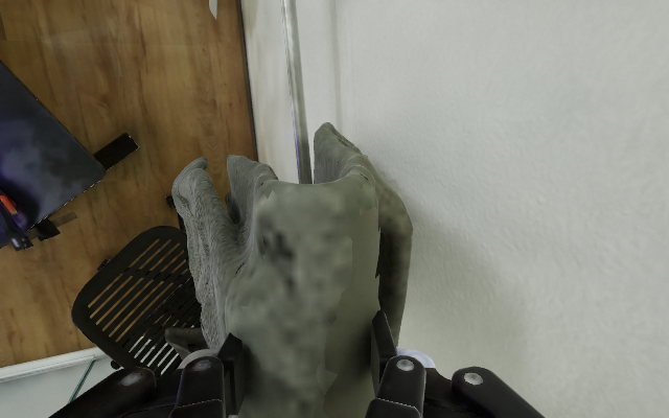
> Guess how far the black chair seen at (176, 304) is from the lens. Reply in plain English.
Looks like 108 cm.
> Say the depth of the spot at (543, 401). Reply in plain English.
22 cm from the camera.
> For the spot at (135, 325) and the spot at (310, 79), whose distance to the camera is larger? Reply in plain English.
The farther one is the spot at (135, 325).
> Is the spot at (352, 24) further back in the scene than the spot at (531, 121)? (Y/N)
Y
